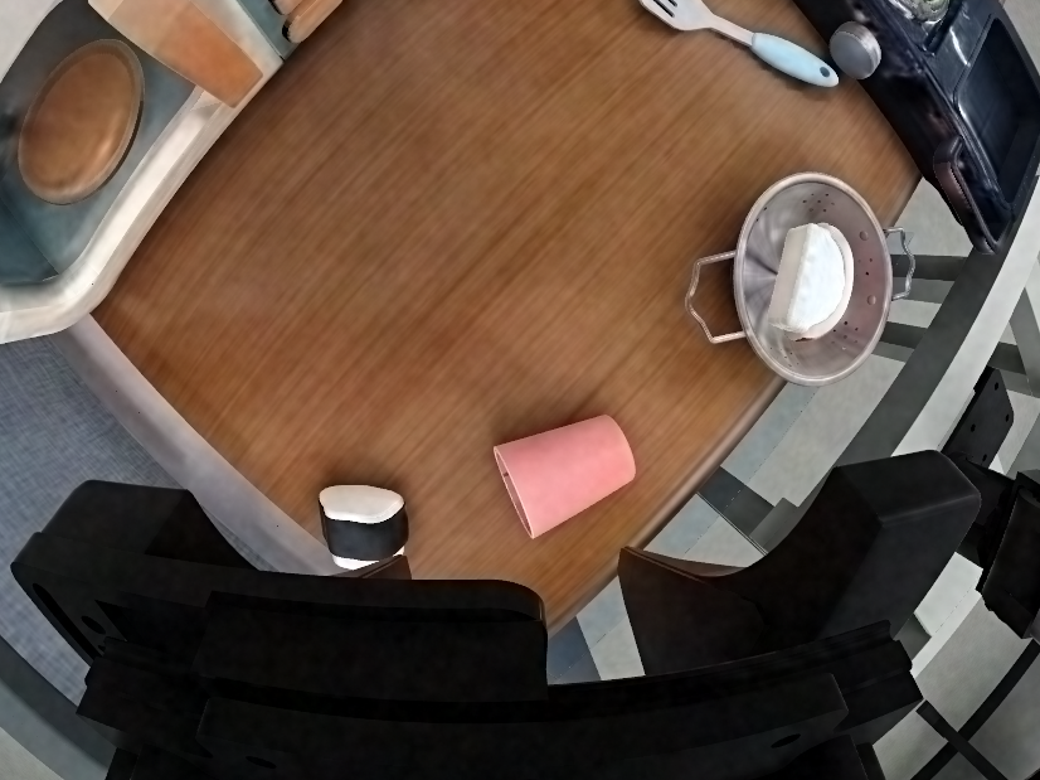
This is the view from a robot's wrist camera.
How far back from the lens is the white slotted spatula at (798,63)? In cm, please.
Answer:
I'd say 22.0 cm.
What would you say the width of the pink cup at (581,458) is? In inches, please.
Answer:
I'd put it at 1.5 in.
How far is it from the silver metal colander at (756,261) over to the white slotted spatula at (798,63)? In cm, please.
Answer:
I'd say 11.1 cm.
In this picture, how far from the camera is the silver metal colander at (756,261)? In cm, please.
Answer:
It's 23.6 cm away.
